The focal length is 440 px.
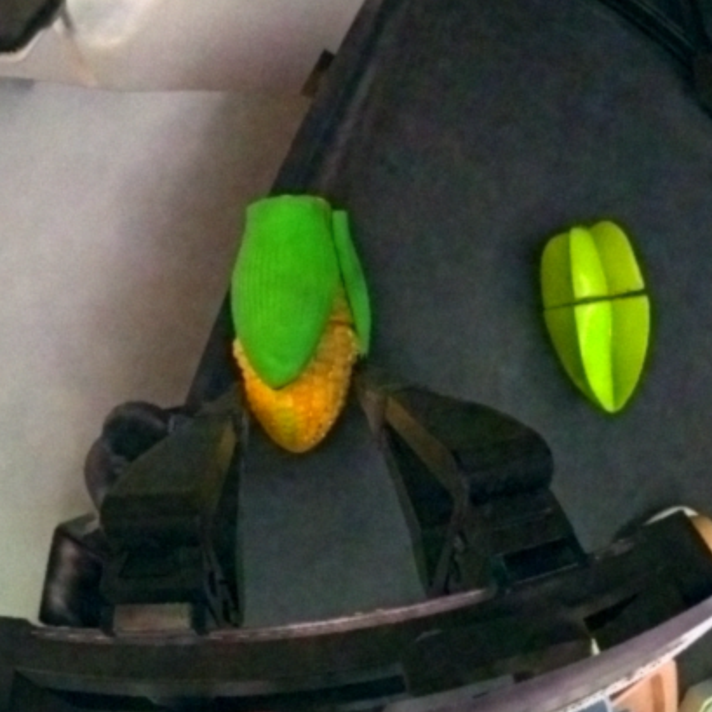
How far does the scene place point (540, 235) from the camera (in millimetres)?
190

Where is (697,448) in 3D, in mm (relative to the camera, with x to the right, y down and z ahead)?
(203, 50, 205)

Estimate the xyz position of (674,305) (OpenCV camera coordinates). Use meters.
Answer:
(0.180, -0.030, 0.205)

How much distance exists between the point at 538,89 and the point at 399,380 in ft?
0.611

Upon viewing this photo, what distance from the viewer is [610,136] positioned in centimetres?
20.4

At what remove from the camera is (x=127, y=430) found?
128 millimetres

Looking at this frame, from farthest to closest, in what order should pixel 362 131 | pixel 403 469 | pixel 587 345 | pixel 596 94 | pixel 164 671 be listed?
pixel 596 94
pixel 362 131
pixel 587 345
pixel 403 469
pixel 164 671

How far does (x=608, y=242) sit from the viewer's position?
0.153 m

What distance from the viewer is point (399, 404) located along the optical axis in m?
0.110

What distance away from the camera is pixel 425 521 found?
4.24 inches

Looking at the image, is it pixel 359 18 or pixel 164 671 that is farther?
pixel 359 18

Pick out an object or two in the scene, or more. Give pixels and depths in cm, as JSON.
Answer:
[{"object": "green toy", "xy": [573, 253], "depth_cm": 15.4}, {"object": "yellow corn", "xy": [324, 394], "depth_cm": 13.1}, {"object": "green husk", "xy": [302, 281], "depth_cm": 12.2}]

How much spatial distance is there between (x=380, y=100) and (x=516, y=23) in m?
0.116

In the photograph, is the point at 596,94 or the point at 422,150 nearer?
the point at 422,150

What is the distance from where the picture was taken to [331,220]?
0.137 metres

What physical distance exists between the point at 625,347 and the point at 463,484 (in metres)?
0.120

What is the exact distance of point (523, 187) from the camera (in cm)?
19.0

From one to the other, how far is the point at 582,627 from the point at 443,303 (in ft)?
0.464
